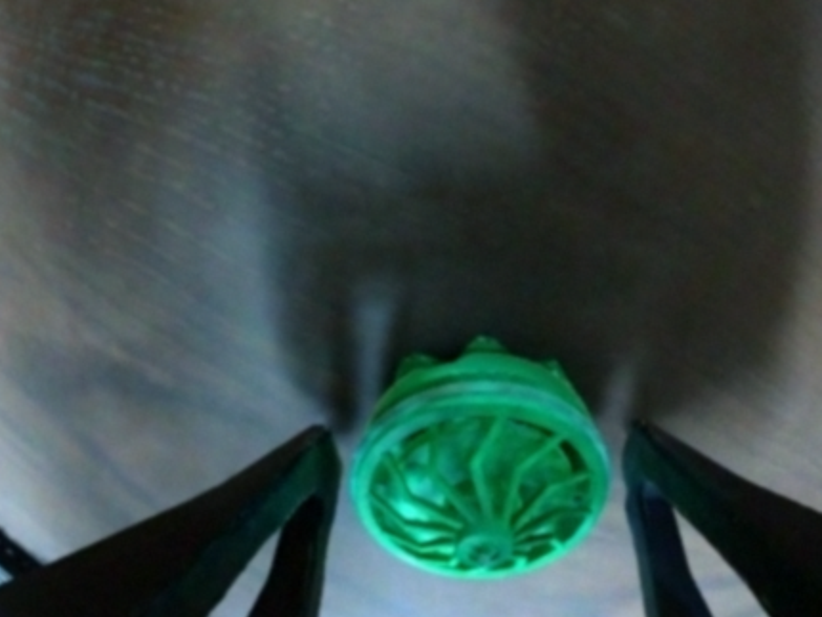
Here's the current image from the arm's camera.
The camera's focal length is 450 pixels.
so is the spot at pixel 94,25 left of the tool tip or what Yes.
How far apart sideways are the gripper tips and the spot at pixel 454,65, and in what direction? (in cm) Count right as positive. -0.6
How far is it, along the gripper's heading, from the fingertips to the spot at pixel 94,25? (in cm) 1.5
